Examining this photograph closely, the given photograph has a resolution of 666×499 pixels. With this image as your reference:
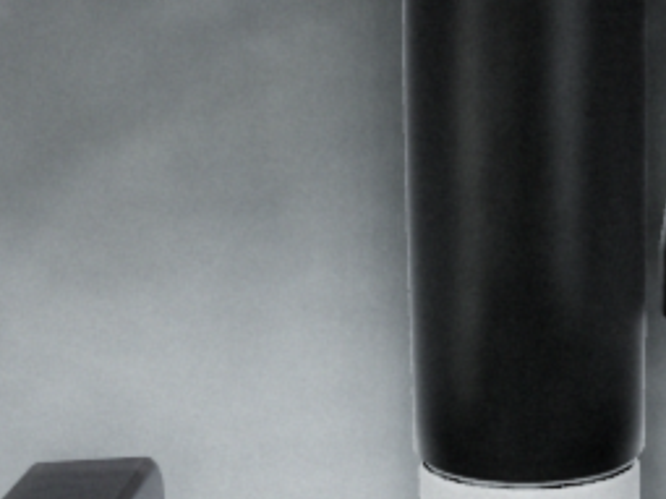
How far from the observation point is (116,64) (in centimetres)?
12.4

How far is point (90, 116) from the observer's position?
0.125 metres

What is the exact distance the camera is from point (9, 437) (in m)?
0.131

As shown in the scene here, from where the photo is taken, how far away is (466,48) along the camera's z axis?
0.095 m

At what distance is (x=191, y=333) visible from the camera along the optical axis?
0.418 ft

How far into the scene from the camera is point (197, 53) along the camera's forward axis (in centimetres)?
12.3

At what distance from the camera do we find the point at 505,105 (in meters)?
0.095

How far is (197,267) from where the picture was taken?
126mm
